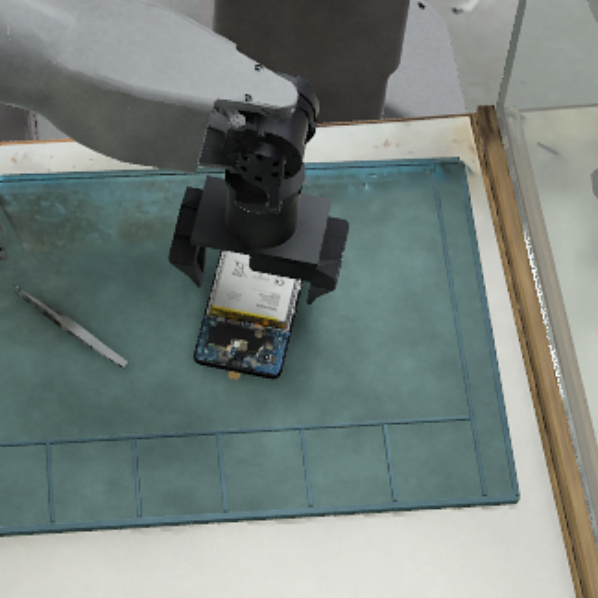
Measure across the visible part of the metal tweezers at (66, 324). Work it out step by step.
True size ≈ 11.4 cm
Endpoints: (17, 291), (127, 364)
Size in pixels = √((127 − 17)² + (364 − 291)²) = 132 px
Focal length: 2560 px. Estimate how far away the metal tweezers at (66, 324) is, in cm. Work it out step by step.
Depth = focal length × true size / size in pixels = 2560 × 11.4 / 132 = 221.1 cm
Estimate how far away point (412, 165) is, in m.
2.23
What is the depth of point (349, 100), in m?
2.50
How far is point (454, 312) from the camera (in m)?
2.15
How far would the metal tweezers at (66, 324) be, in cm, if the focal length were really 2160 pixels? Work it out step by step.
Depth = focal length × true size / size in pixels = 2160 × 11.4 / 132 = 186.5 cm
